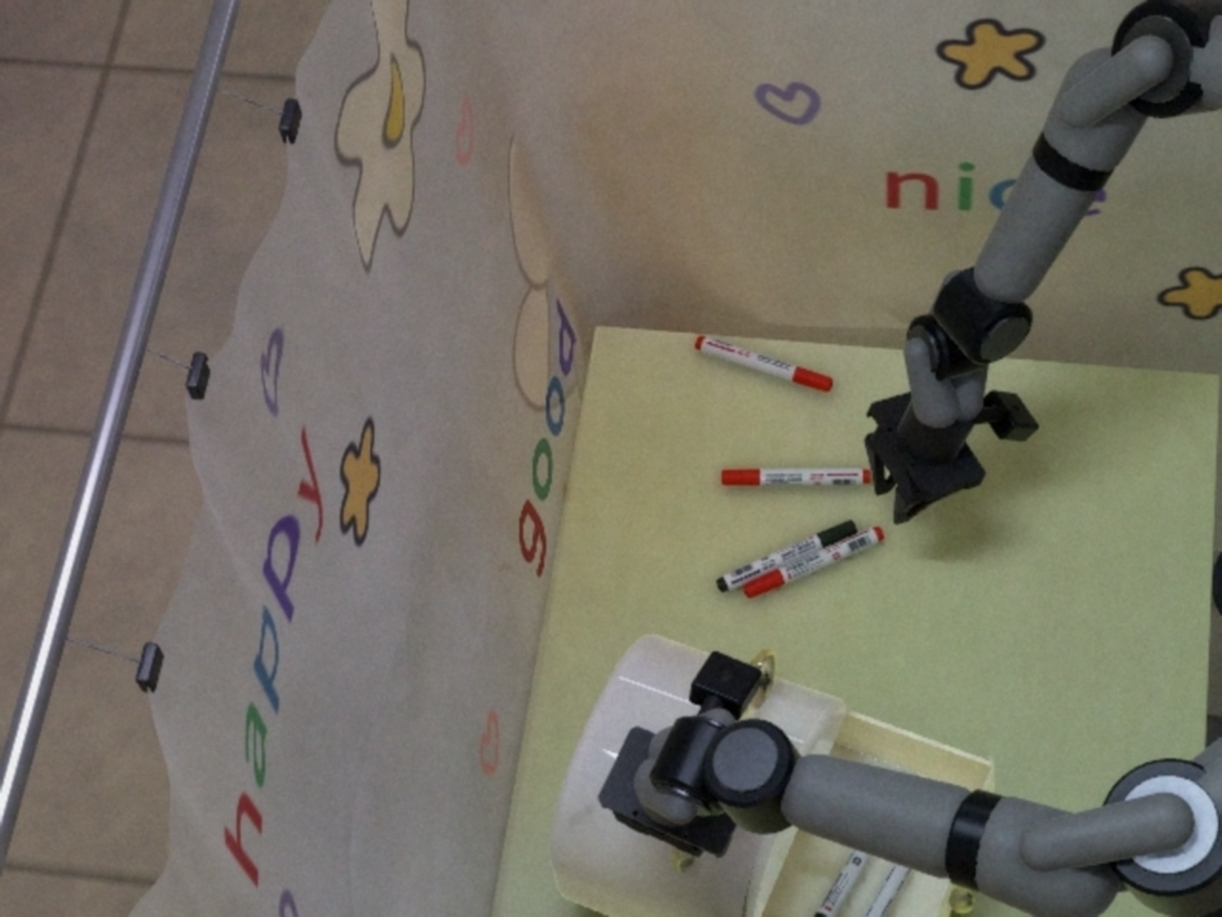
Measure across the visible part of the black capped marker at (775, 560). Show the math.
True span ≈ 10.4 cm
Endpoints: (718, 586), (820, 541)
Apparent span = √((820 − 718)² + (586 − 541)²) = 111 px
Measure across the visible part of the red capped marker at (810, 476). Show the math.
True span ≈ 10.3 cm
Endpoints: (759, 476), (870, 476)
Apparent span = 870 − 759 = 111 px
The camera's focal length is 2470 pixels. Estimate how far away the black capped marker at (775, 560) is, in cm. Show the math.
Depth = focal length × true span ÷ apparent span = 2470 × 10.4 ÷ 111 = 231.4 cm
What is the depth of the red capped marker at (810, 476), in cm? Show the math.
Depth = focal length × true span ÷ apparent span = 2470 × 10.3 ÷ 111 = 229.2 cm
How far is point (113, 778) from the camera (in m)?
3.06
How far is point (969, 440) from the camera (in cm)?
233.0
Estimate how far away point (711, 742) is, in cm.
167.4
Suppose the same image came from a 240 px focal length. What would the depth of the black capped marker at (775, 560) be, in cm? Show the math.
Depth = focal length × true span ÷ apparent span = 240 × 10.4 ÷ 111 = 22.5 cm
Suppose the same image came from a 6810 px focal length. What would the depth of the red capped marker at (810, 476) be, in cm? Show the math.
Depth = focal length × true span ÷ apparent span = 6810 × 10.3 ÷ 111 = 631.9 cm
